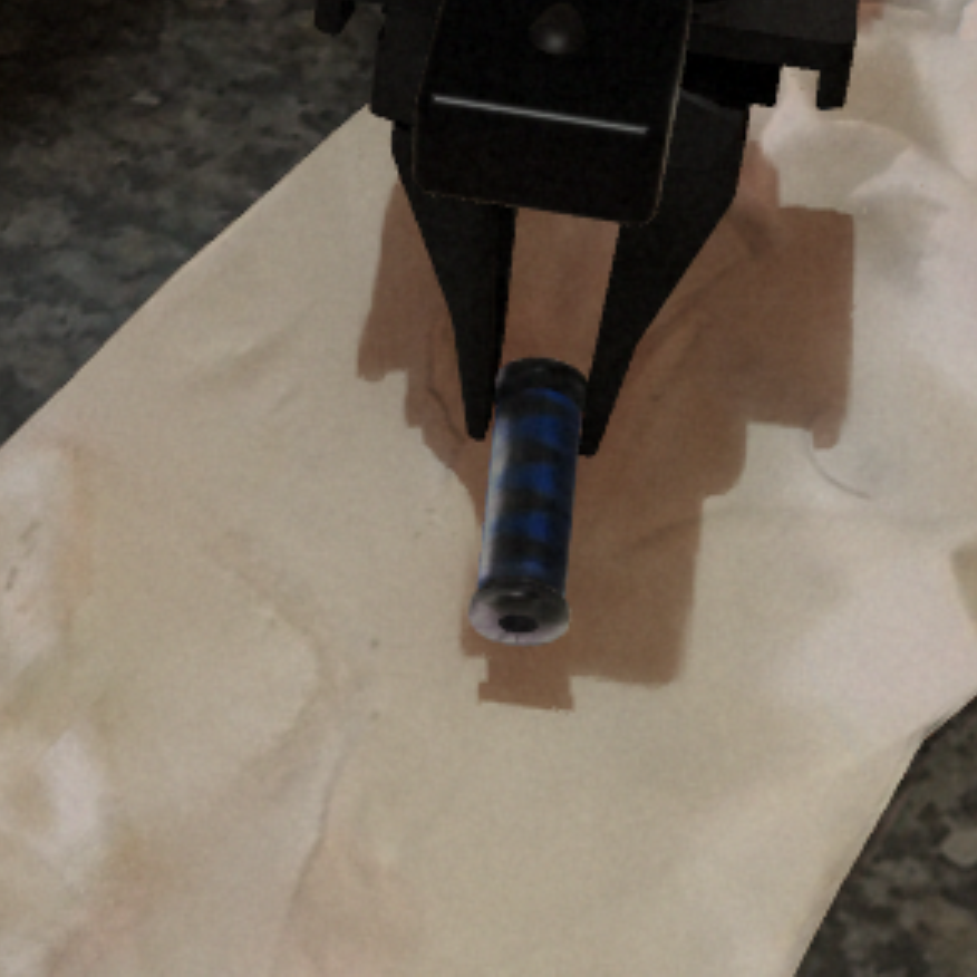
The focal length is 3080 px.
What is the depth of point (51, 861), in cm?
62.6
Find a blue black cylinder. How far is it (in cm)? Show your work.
Position in the image: (500, 610)
Endpoints: (516, 645), (539, 358)
Apparent size = sqrt((539 - 516)^2 + (645 - 358)^2) = 288 px
True size ≈ 6.1 cm
Distance from the camera = focal length * true size / apparent size = 3080 * 6.1 / 288 = 65.2 cm
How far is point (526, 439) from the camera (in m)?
0.631
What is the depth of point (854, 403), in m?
0.686
